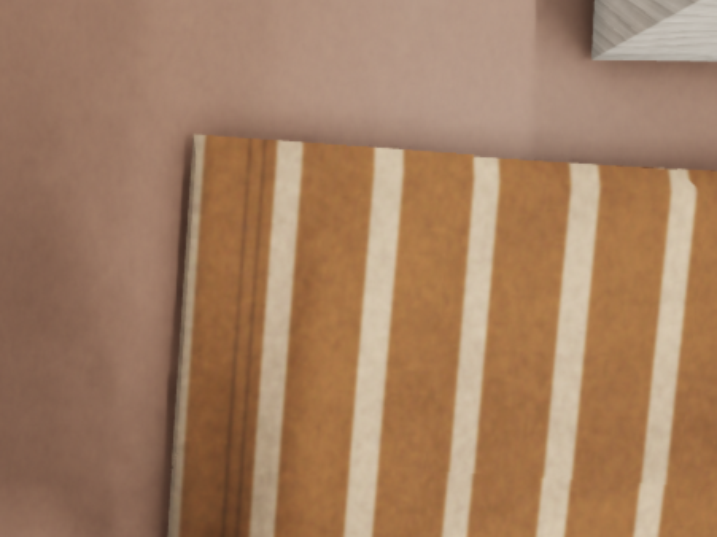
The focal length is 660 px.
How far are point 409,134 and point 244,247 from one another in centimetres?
5.6

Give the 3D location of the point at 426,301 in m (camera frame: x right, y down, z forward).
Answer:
(0.016, 0.009, 0.181)

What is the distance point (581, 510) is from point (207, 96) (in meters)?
0.151

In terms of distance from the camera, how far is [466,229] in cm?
18.3

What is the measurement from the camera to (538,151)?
196 millimetres

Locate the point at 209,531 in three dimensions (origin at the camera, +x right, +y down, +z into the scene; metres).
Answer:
(-0.041, 0.071, 0.170)

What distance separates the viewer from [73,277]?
0.562 feet

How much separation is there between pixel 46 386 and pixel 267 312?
66mm

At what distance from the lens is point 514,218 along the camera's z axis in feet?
0.609

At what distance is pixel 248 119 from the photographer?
180 millimetres

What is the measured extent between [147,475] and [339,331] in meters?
0.068

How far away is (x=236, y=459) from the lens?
0.562 ft

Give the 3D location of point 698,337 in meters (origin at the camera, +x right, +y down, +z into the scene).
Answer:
(0.088, 0.019, 0.196)

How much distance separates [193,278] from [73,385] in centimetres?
4.6

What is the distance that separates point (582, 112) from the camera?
0.199 metres

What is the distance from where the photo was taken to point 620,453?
19.2cm

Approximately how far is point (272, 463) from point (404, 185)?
0.267 ft

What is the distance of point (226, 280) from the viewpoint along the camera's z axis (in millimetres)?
171
